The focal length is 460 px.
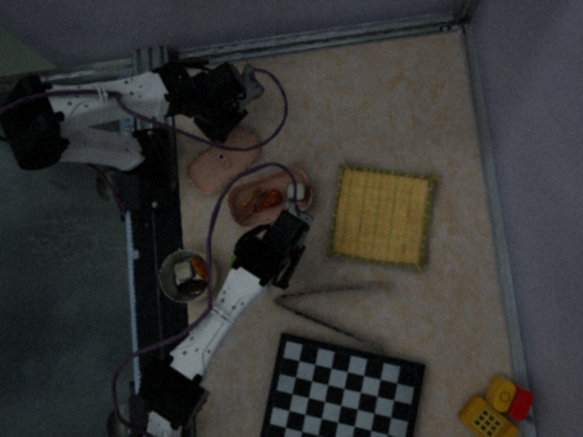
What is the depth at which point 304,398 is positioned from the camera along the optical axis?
992mm

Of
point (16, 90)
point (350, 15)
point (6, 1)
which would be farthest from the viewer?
point (350, 15)

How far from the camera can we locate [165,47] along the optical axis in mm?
1151

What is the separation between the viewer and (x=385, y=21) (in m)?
1.127

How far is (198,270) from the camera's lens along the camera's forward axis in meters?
1.034

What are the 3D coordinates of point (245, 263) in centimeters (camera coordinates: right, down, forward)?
(-7.3, 7.3, 73.1)

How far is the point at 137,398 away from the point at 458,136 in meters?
0.944

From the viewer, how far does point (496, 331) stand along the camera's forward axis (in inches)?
38.68

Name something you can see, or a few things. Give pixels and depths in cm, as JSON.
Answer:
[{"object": "orange brown chicken drumstick", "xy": [269, 199], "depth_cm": 104.8}, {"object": "yellow bamboo mat", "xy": [385, 205], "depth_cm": 103.4}, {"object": "yellow toy", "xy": [499, 401], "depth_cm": 91.2}, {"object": "round open container", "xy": [166, 283], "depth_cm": 103.2}, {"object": "meat", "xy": [247, 211], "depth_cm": 105.4}]

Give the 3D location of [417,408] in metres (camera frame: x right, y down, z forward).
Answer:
(0.267, 0.403, 0.962)

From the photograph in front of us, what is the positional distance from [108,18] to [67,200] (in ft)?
1.444

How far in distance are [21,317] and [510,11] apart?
126.8 cm

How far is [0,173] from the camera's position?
1.164 meters

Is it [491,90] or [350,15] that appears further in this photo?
[350,15]

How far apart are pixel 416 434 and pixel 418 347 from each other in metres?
0.182

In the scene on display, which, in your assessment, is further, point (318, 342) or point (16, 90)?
point (318, 342)

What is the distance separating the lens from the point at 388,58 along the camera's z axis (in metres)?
1.079

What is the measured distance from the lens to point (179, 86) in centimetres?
78.7
